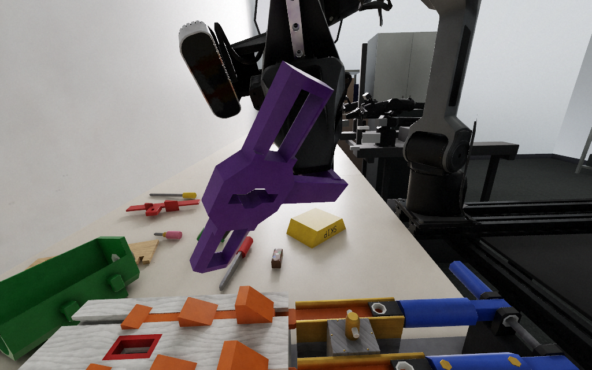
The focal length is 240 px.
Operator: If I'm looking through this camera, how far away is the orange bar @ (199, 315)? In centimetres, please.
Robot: 18.7 centimeters.
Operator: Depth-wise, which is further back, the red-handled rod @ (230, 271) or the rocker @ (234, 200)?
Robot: The red-handled rod.
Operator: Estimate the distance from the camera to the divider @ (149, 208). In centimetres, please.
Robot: 56.4 centimeters.
